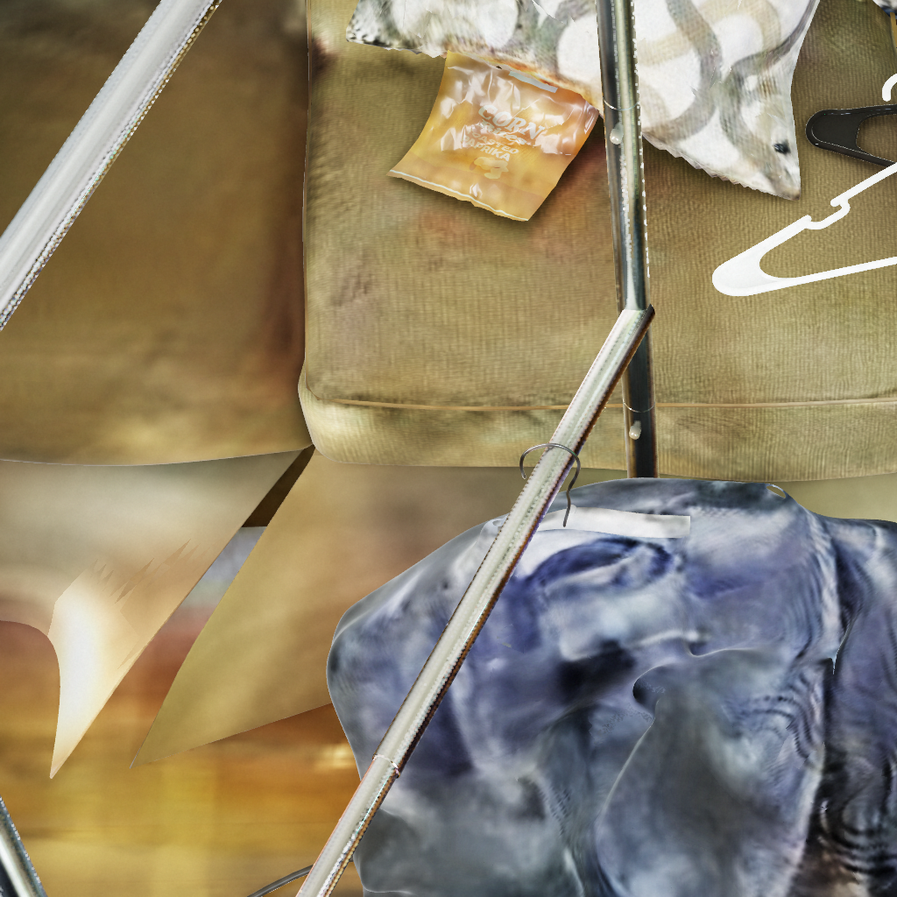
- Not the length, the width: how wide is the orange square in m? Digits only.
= 0.13
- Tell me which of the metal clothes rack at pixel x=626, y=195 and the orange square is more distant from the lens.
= orange square
